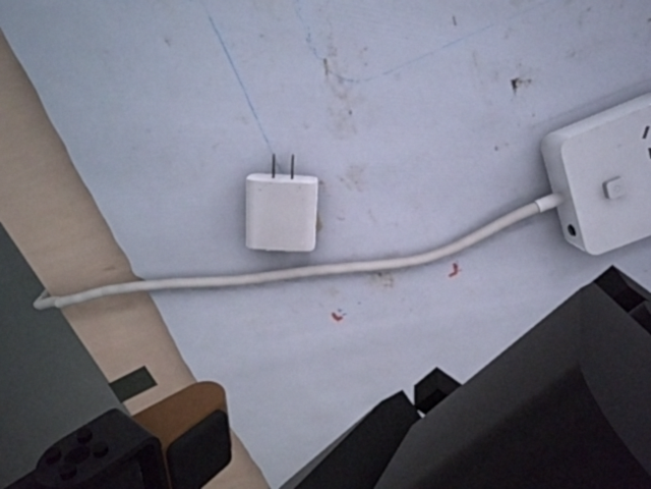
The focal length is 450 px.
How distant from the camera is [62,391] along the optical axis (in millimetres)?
1158

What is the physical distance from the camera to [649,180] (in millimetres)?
294

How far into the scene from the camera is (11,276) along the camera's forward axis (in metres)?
1.06

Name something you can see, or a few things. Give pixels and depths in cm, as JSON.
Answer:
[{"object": "white usb wall charger", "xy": [292, 200], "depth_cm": 29.8}]

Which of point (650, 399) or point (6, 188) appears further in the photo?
point (6, 188)

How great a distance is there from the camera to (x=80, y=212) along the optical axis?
1.136 feet

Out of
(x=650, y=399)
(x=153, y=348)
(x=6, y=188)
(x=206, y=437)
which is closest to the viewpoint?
(x=650, y=399)

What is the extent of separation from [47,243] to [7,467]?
1.25 m

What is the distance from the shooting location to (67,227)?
0.35m

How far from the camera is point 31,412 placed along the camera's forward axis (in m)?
1.18

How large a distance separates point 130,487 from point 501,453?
126 millimetres

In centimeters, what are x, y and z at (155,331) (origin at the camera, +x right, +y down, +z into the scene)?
(-14.2, 7.3, 37.8)

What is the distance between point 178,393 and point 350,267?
0.20m

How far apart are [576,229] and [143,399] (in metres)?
0.37

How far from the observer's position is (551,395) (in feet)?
0.08

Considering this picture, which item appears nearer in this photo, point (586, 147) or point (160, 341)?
point (586, 147)

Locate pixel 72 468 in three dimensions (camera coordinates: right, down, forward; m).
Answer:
(-0.063, 0.055, 0.112)

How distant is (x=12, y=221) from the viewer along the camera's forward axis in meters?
0.35
